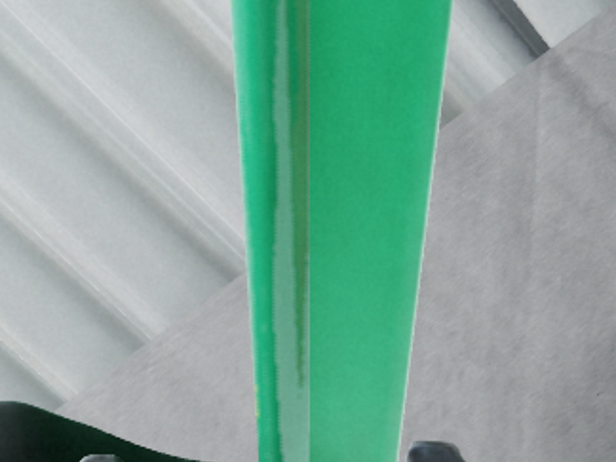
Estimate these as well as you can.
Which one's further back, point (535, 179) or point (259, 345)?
Point (535, 179), I'd say.

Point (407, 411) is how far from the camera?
It's about 621 millimetres away.

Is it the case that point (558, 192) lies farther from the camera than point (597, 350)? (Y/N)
Y.

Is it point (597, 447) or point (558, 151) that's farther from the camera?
Point (558, 151) sits farther back.

